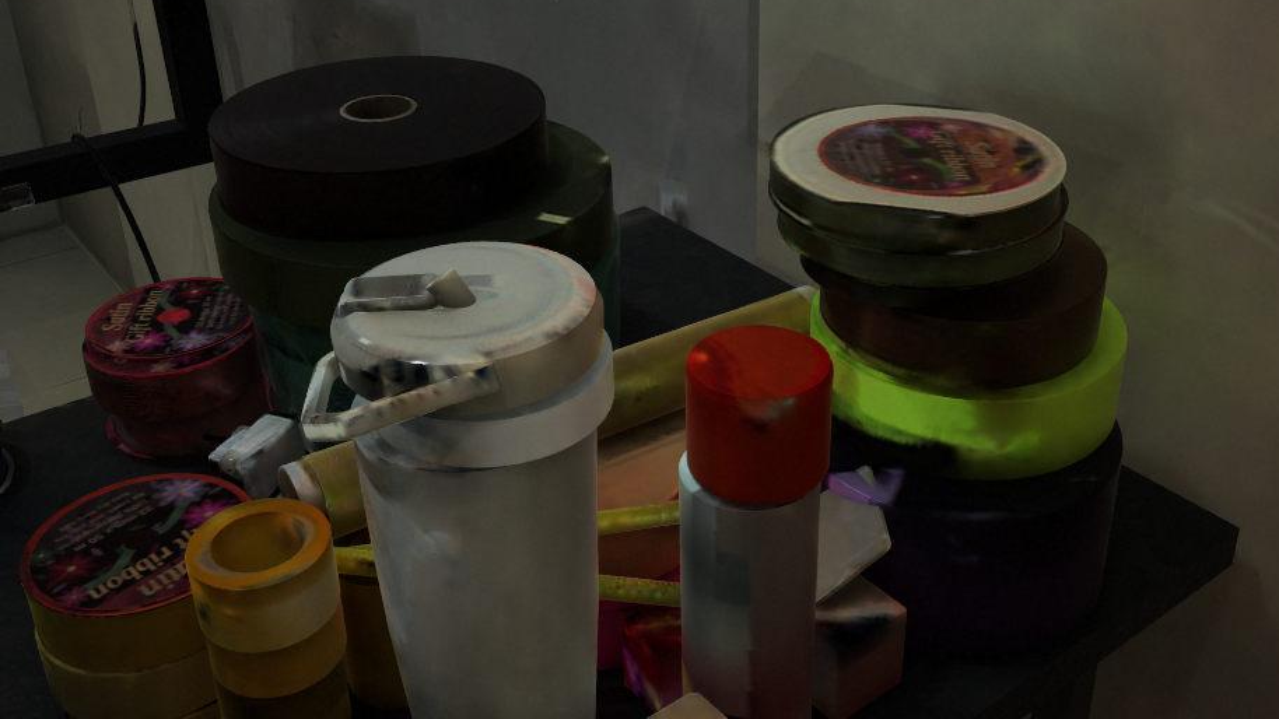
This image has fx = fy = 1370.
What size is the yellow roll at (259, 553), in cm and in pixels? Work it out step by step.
Actual size ≈ 6.1 cm
Edge pixels: (249, 500), (278, 648)
Size in the image = √((278 − 249)² + (648 − 500)²) = 151 px
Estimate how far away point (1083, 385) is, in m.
0.620
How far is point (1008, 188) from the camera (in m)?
0.580
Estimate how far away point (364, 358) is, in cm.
44.8
